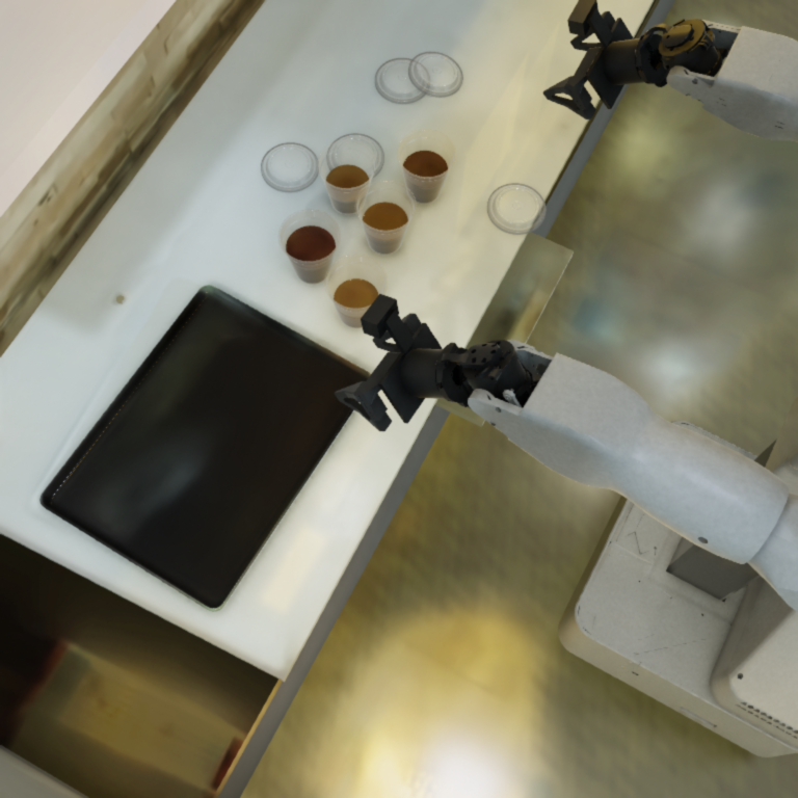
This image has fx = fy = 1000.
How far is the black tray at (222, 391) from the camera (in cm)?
145.0
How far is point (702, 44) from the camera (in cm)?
123.5
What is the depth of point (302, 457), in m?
1.43
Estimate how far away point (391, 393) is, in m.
1.14
